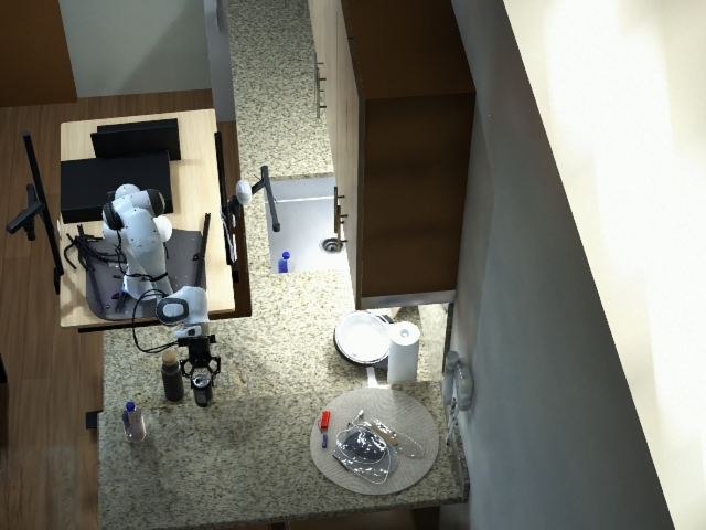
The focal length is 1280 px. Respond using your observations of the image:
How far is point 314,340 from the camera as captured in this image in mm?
4874

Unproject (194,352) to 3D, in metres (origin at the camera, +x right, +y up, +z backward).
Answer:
(-0.542, -0.300, -4.374)

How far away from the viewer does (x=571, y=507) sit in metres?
2.84

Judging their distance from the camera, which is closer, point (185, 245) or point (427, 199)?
point (427, 199)

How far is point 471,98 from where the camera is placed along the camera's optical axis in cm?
357.3

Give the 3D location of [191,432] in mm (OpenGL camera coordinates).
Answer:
(-563, -582, -4447)

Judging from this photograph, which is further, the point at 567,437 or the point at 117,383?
the point at 117,383

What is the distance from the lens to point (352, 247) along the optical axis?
162.28 inches

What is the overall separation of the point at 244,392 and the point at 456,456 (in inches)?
33.75

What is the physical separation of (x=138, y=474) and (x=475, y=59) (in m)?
1.85

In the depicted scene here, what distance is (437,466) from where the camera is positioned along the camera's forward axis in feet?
14.31

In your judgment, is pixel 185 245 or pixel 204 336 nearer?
pixel 204 336

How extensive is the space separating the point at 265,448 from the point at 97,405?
5.095 ft

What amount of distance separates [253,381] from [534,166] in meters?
2.08

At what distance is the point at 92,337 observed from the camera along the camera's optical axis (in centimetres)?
597.3

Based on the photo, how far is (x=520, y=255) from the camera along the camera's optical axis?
316.4cm

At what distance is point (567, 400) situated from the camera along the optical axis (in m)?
2.80
